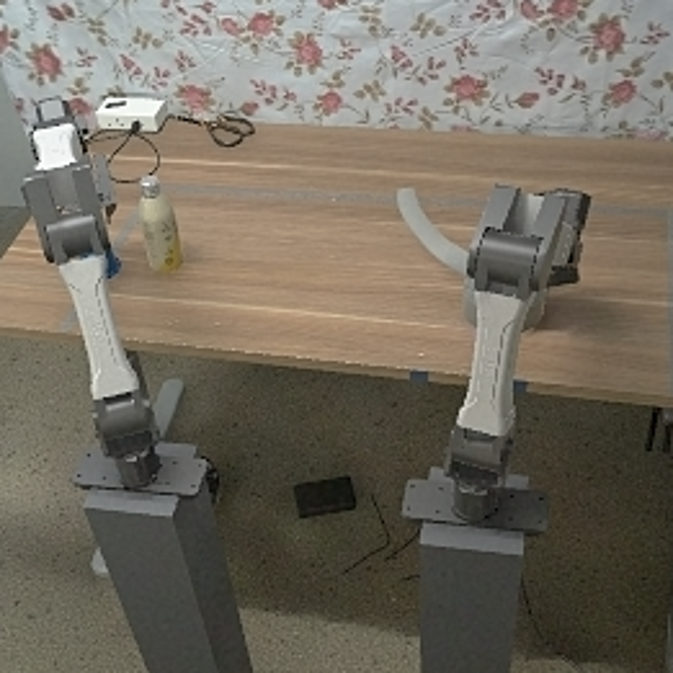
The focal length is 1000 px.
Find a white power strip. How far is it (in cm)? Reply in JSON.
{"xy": [150, 119], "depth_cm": 220.1}
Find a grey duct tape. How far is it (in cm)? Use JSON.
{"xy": [452, 256], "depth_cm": 177.8}
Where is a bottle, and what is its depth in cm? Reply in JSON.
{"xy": [161, 225], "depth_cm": 178.3}
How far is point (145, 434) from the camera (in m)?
1.46
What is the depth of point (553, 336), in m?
1.64
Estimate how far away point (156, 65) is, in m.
2.18
